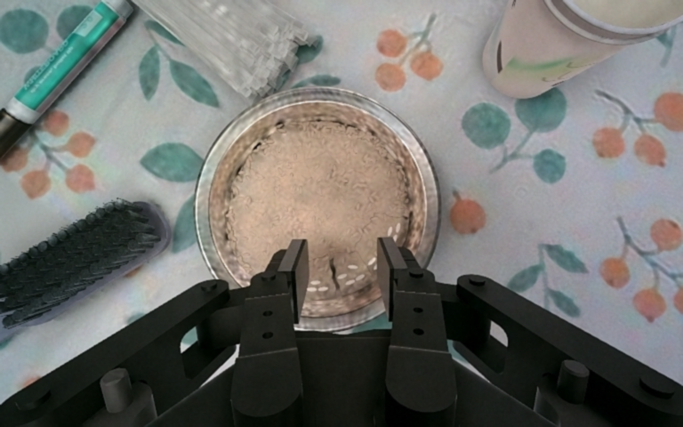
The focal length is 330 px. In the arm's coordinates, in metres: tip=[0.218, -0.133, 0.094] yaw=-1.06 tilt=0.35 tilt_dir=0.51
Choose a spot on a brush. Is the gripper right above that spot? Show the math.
Brush: pixel (112, 255)
Where the gripper would land: (342, 257)
Gap right in the image ≈ -0.130 m
Gap up in the image ≈ 0.004 m
Image right, in the arm's axes = (cos(yaw), sin(yaw)) = (cos(-1.06), sin(-1.06)) = (0.489, -0.872)
Image up, in the arm's axes = (-sin(yaw), cos(yaw)) = (0.872, 0.489)
Move = gap right × image right + gap up × image up = -0.130 × (0.489, -0.872) + 0.004 × (0.872, 0.489) = (-0.060, 0.115) m
Goal = tip + move = (0.218, -0.133) + (-0.060, 0.115) = (0.158, -0.018) m
Distance to move = √((-0.060)² + 0.115²) = 0.130 m
Lined up (within 0.02 m)? 0.130 ≥ 0.02, so no
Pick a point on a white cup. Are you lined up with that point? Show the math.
White cup: pixel (531, 59)
Where the gripper would land: (342, 257)
Gap right in the image ≈ 0.103 m
Gap up in the image ≈ 0.105 m
Image right, in the arm's axes = (cos(yaw), sin(yaw)) = (cos(-1.06), sin(-1.06)) = (0.489, -0.872)
Image up, in the arm's axes = (-sin(yaw), cos(yaw)) = (0.872, 0.489)
Move = gap right × image right + gap up × image up = 0.103 × (0.489, -0.872) + 0.105 × (0.872, 0.489) = (0.142, -0.038) m
Goal = tip + move = (0.218, -0.133) + (0.142, -0.038) = (0.360, -0.171) m
Distance to move = √(0.142² + (-0.038)²) = 0.147 m
Lined up (within 0.02 m)? 0.147 ≥ 0.02, so no
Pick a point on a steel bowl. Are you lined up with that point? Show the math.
Steel bowl: pixel (249, 128)
Where the gripper would land: (342, 257)
Gap right in the image ≈ -0.051 m
Gap up in the image ≈ 0.073 m
Image right, in the arm's axes = (cos(yaw), sin(yaw)) = (cos(-1.06), sin(-1.06)) = (0.489, -0.872)
Image up, in the arm's axes = (-sin(yaw), cos(yaw)) = (0.872, 0.489)
Move = gap right × image right + gap up × image up = -0.051 × (0.489, -0.872) + 0.073 × (0.872, 0.489) = (0.039, 0.080) m
Goal = tip + move = (0.218, -0.133) + (0.039, 0.080) = (0.257, -0.053) m
Distance to move = √(0.039² + 0.080²) = 0.089 m
Lined up (within 0.02 m)? 0.089 ≥ 0.02, so no
